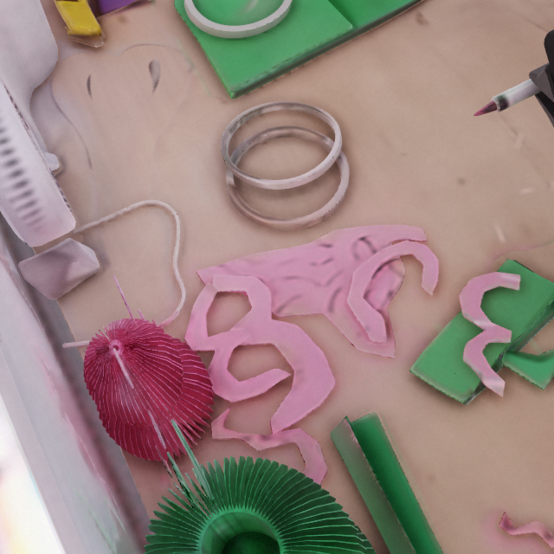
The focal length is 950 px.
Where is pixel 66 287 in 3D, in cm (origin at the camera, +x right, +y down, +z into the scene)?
(-14.2, 0.7, 63.8)

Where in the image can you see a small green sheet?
(275,47)

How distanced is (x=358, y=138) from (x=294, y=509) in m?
0.334

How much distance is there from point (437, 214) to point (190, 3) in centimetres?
26.3

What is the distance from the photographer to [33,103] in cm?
72.9

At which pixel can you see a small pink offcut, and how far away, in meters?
(529, 528), 0.540 meters

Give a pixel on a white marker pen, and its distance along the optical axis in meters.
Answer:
(512, 96), 0.534 meters

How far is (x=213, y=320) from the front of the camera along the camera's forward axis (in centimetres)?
62.5

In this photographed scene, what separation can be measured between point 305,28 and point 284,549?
1.453 feet

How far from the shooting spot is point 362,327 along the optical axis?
0.612m

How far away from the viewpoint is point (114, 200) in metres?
0.679

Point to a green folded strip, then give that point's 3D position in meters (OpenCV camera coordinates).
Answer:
(373, 449), at (0.058, 0.104, 0.572)

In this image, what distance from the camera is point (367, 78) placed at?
71.5 cm

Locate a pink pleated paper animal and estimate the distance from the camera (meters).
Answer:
(150,364), 0.531 meters

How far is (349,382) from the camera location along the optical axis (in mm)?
596

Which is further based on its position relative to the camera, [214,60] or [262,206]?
[214,60]

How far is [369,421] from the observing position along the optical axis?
0.581 m

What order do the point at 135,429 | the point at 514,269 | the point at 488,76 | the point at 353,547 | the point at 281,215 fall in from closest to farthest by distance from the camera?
the point at 353,547 → the point at 135,429 → the point at 514,269 → the point at 281,215 → the point at 488,76

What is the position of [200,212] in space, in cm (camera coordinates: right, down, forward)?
(-5.4, -4.5, 66.8)

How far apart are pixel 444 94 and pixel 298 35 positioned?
0.122 m

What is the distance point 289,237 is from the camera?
25.66 inches
